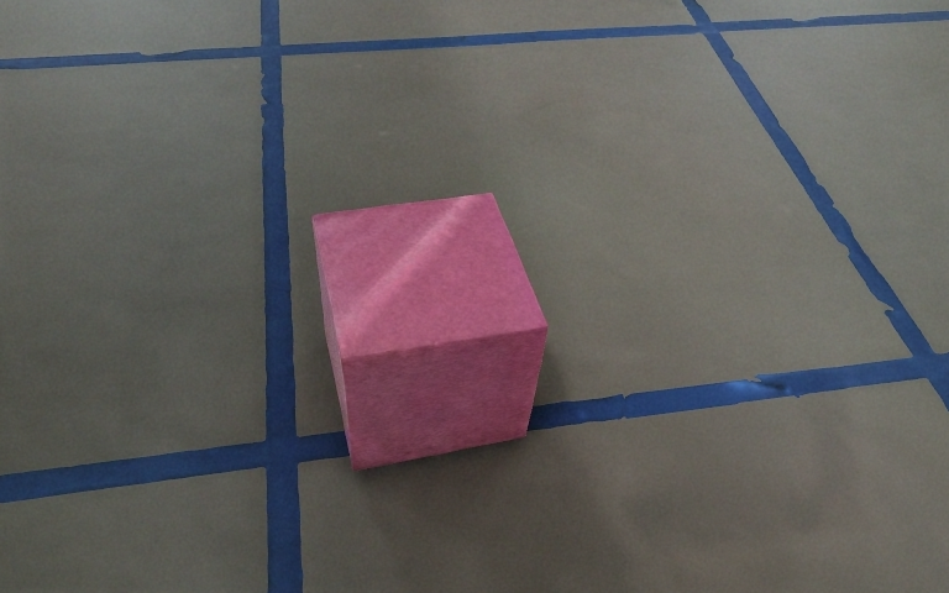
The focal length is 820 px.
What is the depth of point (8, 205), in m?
0.336
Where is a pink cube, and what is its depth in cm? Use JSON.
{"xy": [412, 353], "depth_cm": 22.6}
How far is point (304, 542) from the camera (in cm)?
24.8
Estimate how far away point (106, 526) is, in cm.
24.8
